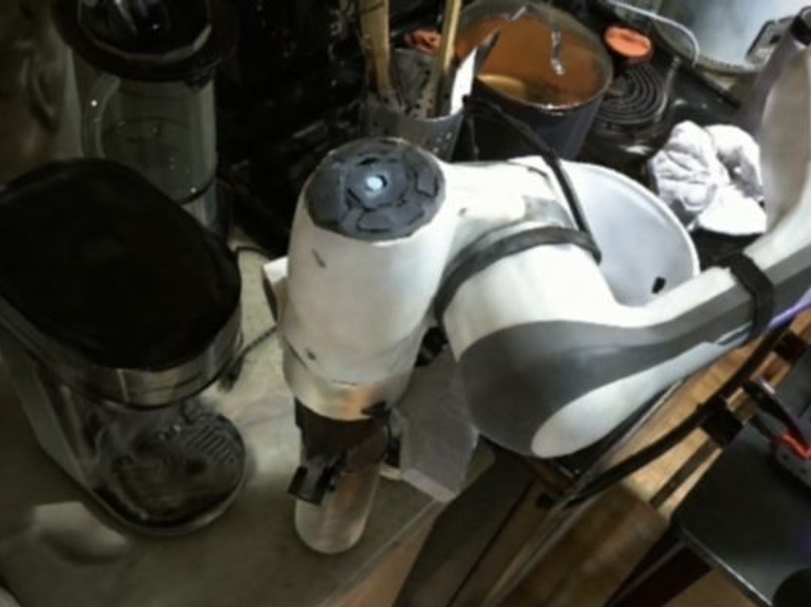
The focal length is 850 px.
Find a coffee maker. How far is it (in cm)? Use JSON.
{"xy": [71, 291], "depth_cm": 61.2}
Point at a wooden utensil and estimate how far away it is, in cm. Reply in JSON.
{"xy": [377, 23], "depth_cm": 87.3}
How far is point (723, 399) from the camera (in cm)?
108.0
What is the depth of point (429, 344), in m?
0.97
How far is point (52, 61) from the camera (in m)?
0.90
